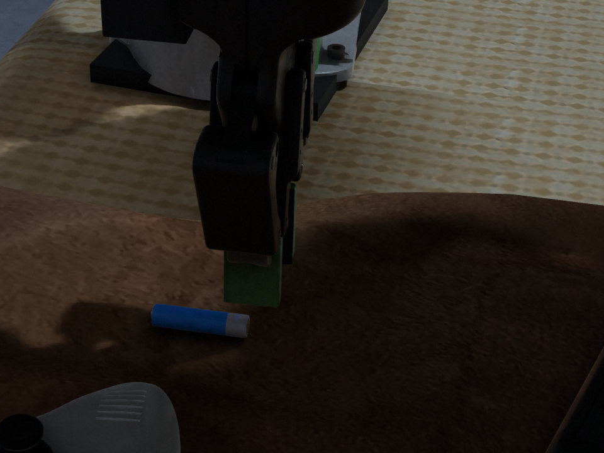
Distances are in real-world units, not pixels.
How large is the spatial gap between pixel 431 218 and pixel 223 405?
208 mm

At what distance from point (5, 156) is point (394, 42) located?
32.6 cm

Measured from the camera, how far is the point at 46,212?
2.174 ft

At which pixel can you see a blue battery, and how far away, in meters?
(204, 322), 0.577 meters

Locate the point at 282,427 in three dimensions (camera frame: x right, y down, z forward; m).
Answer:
(-0.007, 0.077, 0.497)

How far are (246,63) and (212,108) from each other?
3.7 cm

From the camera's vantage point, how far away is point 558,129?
0.899m

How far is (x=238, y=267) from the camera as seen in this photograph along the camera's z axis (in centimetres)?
52.5

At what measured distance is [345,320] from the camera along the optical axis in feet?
1.951

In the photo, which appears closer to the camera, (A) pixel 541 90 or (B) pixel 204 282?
(B) pixel 204 282

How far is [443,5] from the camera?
1069 mm

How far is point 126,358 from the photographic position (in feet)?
1.852

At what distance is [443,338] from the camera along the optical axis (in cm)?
58.3

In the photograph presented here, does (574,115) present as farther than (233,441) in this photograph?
Yes

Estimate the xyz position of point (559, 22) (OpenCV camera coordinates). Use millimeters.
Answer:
(207, -164, 1050)

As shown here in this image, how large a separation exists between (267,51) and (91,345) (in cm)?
18.4

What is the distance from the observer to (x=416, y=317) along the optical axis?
597mm
